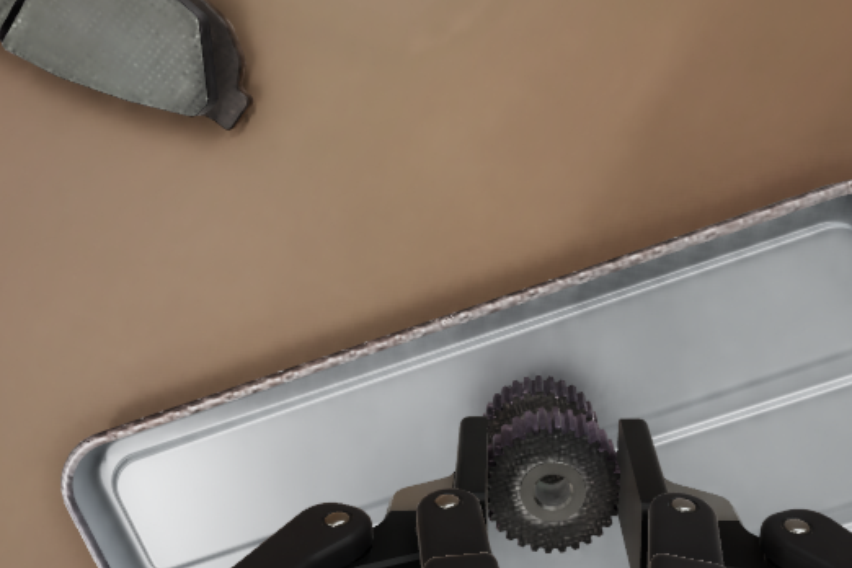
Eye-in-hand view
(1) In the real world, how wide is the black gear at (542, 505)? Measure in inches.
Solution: 1.2 inches
